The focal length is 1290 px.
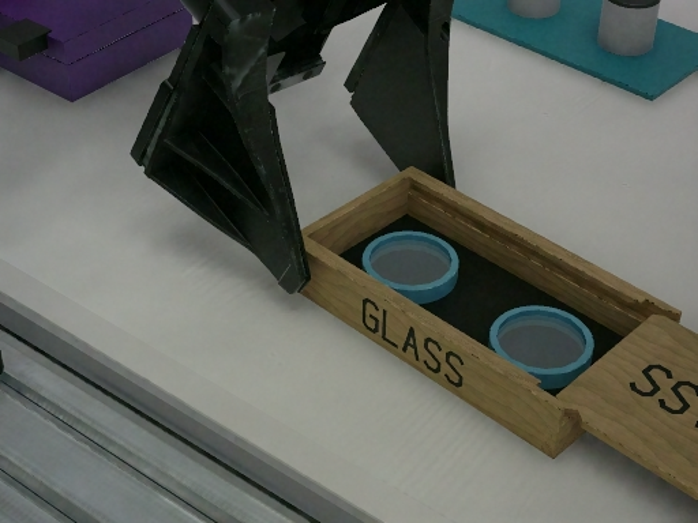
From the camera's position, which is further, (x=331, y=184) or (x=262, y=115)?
(x=331, y=184)

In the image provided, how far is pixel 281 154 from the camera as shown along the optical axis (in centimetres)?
49.4

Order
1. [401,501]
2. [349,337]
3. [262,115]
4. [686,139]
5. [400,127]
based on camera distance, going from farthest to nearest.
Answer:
1. [686,139]
2. [400,127]
3. [349,337]
4. [262,115]
5. [401,501]

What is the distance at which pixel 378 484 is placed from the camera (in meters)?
0.454

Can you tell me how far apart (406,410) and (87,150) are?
230 mm

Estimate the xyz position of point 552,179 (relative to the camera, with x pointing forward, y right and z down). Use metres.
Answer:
(0.606, 0.096, -0.039)

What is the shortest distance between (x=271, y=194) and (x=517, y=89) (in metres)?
0.222

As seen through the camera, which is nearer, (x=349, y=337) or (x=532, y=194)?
(x=349, y=337)

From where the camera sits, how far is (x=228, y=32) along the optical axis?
17.83 inches

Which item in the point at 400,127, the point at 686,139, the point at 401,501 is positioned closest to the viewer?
the point at 401,501

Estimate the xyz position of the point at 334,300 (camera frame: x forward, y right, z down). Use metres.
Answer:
(0.519, -0.006, 0.016)

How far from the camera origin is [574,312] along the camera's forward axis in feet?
1.709

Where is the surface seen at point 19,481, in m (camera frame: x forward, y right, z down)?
(0.462, -0.118, 0.079)

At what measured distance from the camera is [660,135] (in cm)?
63.8

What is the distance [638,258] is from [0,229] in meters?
0.281

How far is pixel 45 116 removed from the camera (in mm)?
644

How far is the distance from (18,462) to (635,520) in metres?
0.218

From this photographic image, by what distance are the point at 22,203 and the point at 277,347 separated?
154mm

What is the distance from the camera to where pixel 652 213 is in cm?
58.5

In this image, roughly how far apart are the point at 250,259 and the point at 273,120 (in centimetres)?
8.5

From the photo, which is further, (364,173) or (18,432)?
(364,173)

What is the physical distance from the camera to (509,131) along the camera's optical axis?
63.9 centimetres

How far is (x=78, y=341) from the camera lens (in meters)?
0.515
